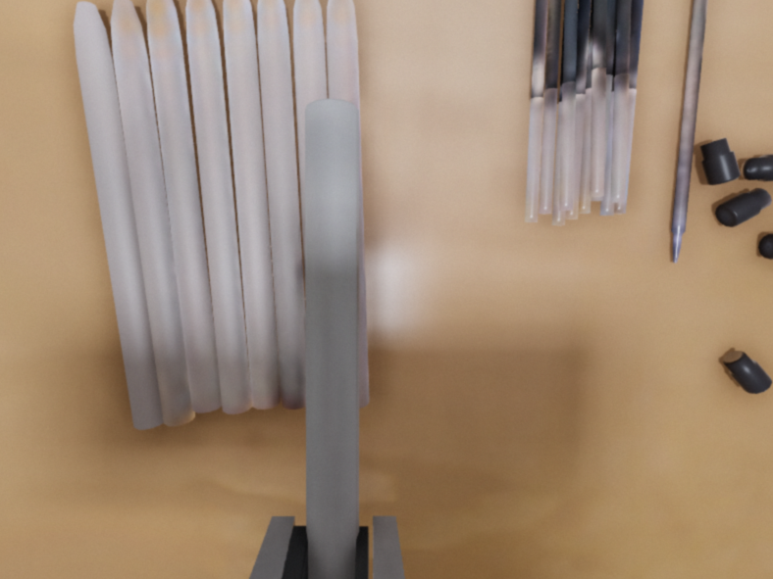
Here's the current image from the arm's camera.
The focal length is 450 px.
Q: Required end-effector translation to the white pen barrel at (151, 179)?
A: left: 57 millimeters, up: 64 millimeters and forward: 65 millimeters
